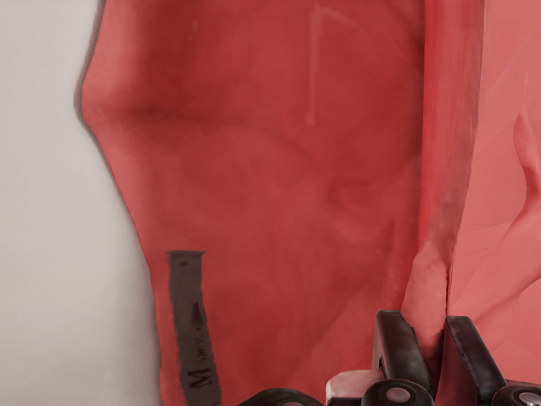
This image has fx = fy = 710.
Prompt: distance camera the spot at (16, 167)
Response: Close to 0.218 m.

Prompt: The spot at (407, 21) vs the spot at (461, 59): is the first one farther from the camera? Write 1 for yes and 0 for no.
Response: 1

Prompt: I want to know how far the spot at (16, 167) is from the spot at (407, 21).
Response: I'd say 0.161 m.

Prompt: depth from camera for the spot at (320, 404)
Response: About 0.117 m from the camera.

Prompt: Identify whichever of the spot at (411, 386) and the spot at (63, 20) lies farther from the camera.
Response: The farther one is the spot at (63, 20).

Prompt: Quick one: depth of the spot at (27, 109)?
Response: Roughly 0.217 m from the viewpoint.

